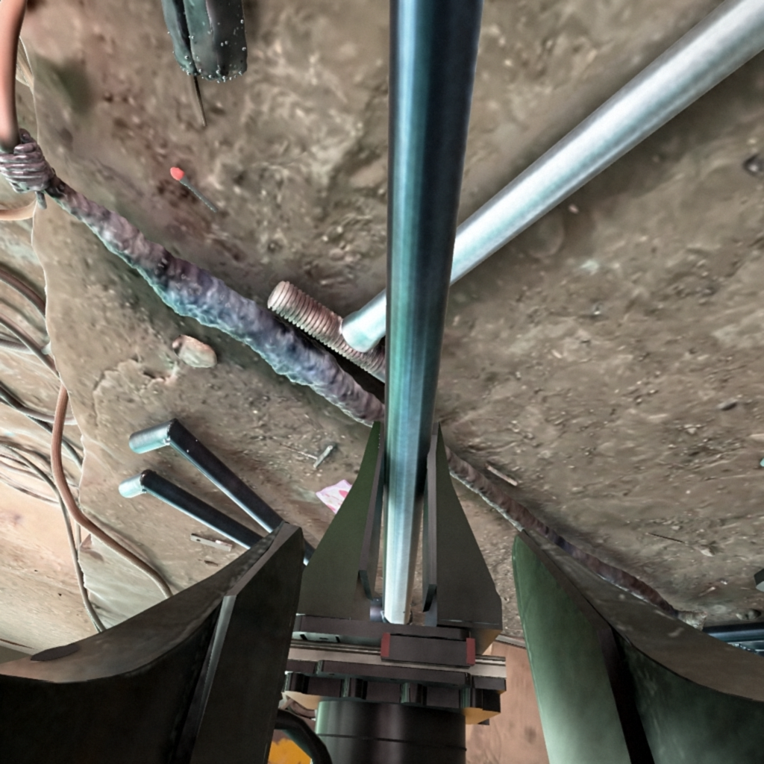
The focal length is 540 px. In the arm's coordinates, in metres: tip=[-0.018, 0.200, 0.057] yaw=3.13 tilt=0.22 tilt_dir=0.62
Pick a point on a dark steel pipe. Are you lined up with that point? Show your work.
Dark steel pipe: pixel (415, 160)
Going straight down, the gripper lands at: (437, 357)
Error right in the image ~ -0.009 m
Error up in the image ~ 0.067 m
Image right, in the arm's axes = (cos(yaw), sin(yaw)) = (cos(3.13), sin(3.13)) = (-1.000, 0.012)
Image up, in the arm's axes = (-sin(yaw), cos(yaw)) = (-0.012, -1.000)
Move = error right * image right + error up * image up = -0.009 * (-1.000, 0.012) + 0.067 * (-0.012, -1.000) = (0.008, -0.067) m
Target = tip + move = (-0.018, 0.200) + (0.008, -0.067) = (-0.010, 0.133) m
Length of the move = sqrt(0.008**2 + (-0.067)**2) = 0.067 m
Lined up (within 0.02 m)? 0.067 >= 0.02, so no
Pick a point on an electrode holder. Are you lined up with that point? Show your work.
Electrode holder: pixel (192, 24)
Going straight down, the gripper lands at: (437, 357)
Error right in the image ~ -0.107 m
Error up in the image ~ 0.066 m
Image right, in the arm's axes = (cos(yaw), sin(yaw)) = (cos(3.13), sin(3.13)) = (-1.000, 0.012)
Image up, in the arm's axes = (-sin(yaw), cos(yaw)) = (-0.012, -1.000)
Move = error right * image right + error up * image up = -0.107 * (-1.000, 0.012) + 0.066 * (-0.012, -1.000) = (0.106, -0.067) m
Target = tip + move = (-0.018, 0.200) + (0.106, -0.067) = (0.088, 0.133) m
Length of the move = sqrt(0.106**2 + (-0.067)**2) = 0.125 m
Lined up (within 0.02 m)? 0.125 >= 0.02, so no
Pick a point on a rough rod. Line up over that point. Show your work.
Rough rod: pixel (167, 280)
Going straight down, the gripper lands at: (437, 357)
Error right in the image ~ -0.161 m
Error up in the image ~ -0.061 m (measured in the arm's xy plane; from this camera angle, the point appears above the landing spot)
Image right, in the arm's axes = (cos(yaw), sin(yaw)) = (cos(3.13), sin(3.13)) = (-1.000, 0.012)
Image up, in the arm's axes = (-sin(yaw), cos(yaw)) = (-0.012, -1.000)
Move = error right * image right + error up * image up = -0.161 * (-1.000, 0.012) + (-0.061) * (-0.012, -1.000) = (0.162, 0.059) m
Target = tip + move = (-0.018, 0.200) + (0.162, 0.059) = (0.144, 0.259) m
Length of the move = sqrt(0.162**2 + 0.059**2) = 0.172 m
Lined up before the move (within 0.02 m)? 0.172 >= 0.02, so no
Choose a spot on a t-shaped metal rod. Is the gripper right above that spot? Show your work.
T-shaped metal rod: pixel (741, 23)
Going straight down, the gripper lands at: (437, 357)
Error right in the image ~ 0.082 m
Error up in the image ~ 0.068 m
Image right, in the arm's axes = (cos(yaw), sin(yaw)) = (cos(3.13), sin(3.13)) = (-1.000, 0.012)
Image up, in the arm's axes = (-sin(yaw), cos(yaw)) = (-0.012, -1.000)
Move = error right * image right + error up * image up = 0.082 * (-1.000, 0.012) + 0.068 * (-0.012, -1.000) = (-0.083, -0.067) m
Target = tip + move = (-0.018, 0.200) + (-0.083, -0.067) = (-0.101, 0.133) m
Length of the move = sqrt((-0.083)**2 + (-0.067)**2) = 0.107 m
Lined up (within 0.02 m)? 0.107 >= 0.02, so no
